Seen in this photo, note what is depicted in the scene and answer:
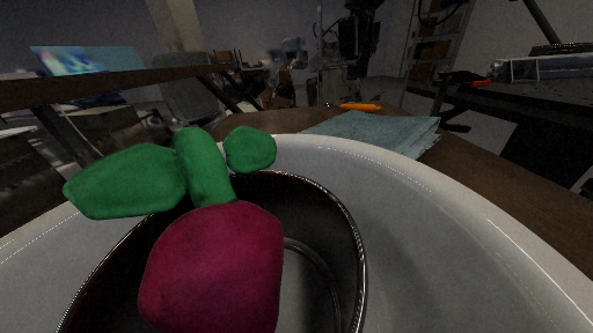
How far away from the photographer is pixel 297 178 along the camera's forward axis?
0.318ft

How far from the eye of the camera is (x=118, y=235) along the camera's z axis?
10.2cm

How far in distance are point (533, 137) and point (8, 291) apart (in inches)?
22.56

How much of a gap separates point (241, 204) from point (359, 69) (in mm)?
437

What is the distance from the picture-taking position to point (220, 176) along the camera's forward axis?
85 millimetres

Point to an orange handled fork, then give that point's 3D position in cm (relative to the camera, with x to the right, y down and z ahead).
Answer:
(364, 108), at (15.8, -13.7, 40.7)

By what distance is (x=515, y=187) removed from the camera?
0.17 metres

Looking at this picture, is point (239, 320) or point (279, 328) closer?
point (239, 320)

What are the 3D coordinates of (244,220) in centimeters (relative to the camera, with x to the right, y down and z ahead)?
(-2.3, 2.4, 7.7)

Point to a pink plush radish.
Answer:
[239,245]

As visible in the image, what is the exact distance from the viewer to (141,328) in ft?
0.23

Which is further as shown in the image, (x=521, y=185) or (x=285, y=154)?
(x=521, y=185)

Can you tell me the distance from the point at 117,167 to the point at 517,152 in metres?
0.54

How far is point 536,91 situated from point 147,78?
1.840 ft

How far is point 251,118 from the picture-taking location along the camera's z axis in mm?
454

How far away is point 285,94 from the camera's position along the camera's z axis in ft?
6.67

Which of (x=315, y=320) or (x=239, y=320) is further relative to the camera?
(x=315, y=320)

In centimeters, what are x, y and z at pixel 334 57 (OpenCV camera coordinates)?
(25.8, -75.0, 119.6)

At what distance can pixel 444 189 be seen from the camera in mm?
80
